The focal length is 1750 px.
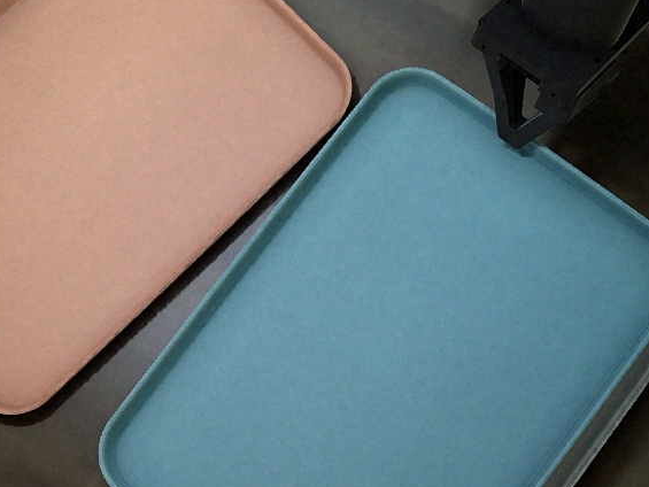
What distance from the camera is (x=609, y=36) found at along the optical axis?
91.8cm

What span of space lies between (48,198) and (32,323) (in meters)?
0.080

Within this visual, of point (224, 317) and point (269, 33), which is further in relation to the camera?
point (269, 33)

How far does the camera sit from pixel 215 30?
110.9cm

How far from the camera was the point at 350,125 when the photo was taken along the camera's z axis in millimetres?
1024

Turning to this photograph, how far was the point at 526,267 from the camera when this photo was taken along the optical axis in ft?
3.299

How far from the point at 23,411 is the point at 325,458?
7.51 inches

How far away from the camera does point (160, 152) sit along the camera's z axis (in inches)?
43.08

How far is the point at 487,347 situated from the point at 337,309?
8.9 cm

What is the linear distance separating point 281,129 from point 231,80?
46mm

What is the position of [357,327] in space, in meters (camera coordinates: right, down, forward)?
(0.019, 0.049, 1.008)

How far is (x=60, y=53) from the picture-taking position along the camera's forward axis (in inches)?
43.94

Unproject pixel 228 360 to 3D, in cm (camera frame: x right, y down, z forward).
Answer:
(-5.6, 6.7, 101.2)

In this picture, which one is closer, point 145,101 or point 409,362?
point 409,362

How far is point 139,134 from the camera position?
1098 mm

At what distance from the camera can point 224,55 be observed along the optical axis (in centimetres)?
110.4
